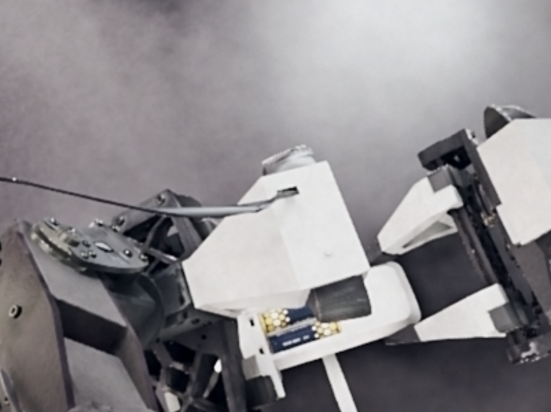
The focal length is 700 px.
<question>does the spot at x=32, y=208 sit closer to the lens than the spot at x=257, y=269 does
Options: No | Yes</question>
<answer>No</answer>
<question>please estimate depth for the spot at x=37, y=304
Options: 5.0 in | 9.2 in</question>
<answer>9.2 in</answer>
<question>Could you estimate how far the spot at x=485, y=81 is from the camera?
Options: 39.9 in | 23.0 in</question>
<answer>23.0 in</answer>
